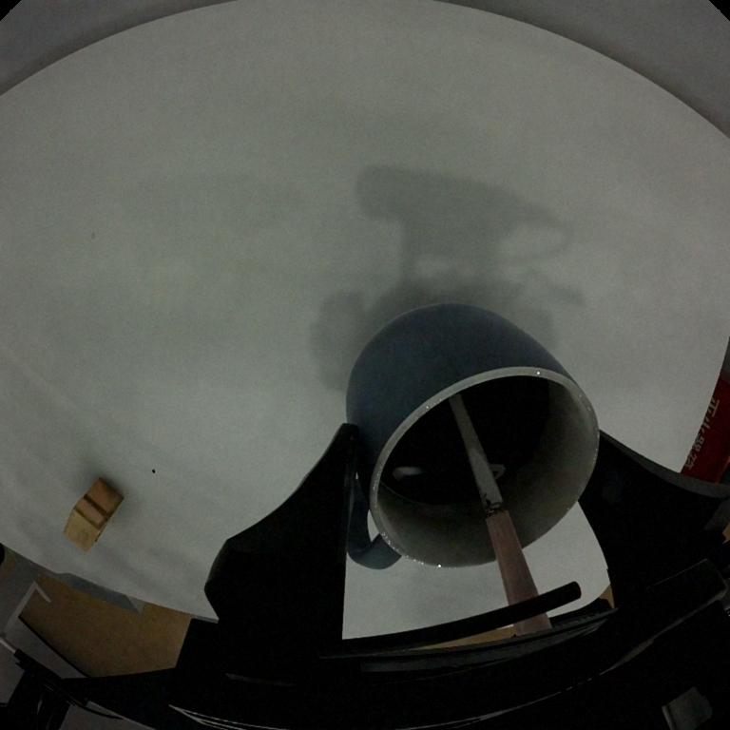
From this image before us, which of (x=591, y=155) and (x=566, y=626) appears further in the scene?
(x=591, y=155)

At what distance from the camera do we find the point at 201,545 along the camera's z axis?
0.844 feet

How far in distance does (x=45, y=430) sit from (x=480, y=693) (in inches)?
14.10

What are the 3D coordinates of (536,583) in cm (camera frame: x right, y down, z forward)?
(19.0, 24.2, 29.8)

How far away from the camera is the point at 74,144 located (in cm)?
14.0

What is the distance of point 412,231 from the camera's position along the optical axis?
0.175 meters

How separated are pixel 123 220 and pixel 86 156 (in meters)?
0.062

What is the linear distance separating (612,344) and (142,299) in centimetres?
31.6

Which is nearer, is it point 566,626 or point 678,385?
point 566,626

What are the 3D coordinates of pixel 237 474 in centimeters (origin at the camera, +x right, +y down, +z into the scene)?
(-9.2, 7.9, 22.8)

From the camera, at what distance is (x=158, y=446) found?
0.219m

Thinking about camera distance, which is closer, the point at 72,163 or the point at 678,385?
the point at 72,163

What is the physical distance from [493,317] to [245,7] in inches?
9.13

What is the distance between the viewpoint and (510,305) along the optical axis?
0.191 meters

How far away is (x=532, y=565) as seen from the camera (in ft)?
0.927

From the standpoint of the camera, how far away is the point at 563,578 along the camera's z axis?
300 millimetres

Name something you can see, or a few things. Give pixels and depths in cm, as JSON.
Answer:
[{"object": "spoon", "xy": [515, 574], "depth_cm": 9.5}, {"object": "wooden block", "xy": [79, 519], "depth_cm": 19.3}]

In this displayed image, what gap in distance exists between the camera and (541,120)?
0.150m
